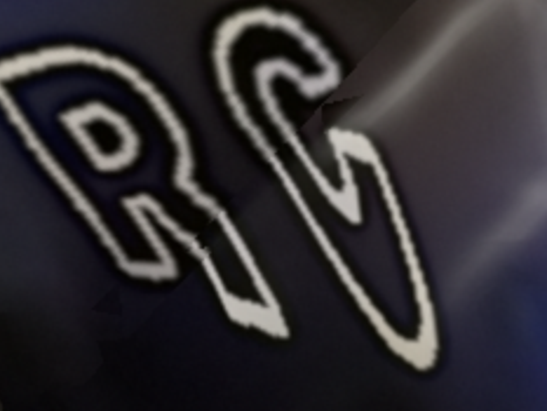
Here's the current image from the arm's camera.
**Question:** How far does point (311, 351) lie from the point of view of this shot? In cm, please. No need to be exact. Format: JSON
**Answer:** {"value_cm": 13}

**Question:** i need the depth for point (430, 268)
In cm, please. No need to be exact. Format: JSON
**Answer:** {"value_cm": 12}

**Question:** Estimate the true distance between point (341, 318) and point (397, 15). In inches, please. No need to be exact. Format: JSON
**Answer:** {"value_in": 1}

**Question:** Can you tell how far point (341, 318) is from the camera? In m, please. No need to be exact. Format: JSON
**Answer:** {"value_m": 0.12}

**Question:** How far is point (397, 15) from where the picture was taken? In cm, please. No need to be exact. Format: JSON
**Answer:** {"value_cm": 12}

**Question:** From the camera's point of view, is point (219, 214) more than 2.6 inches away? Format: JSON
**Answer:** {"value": true}

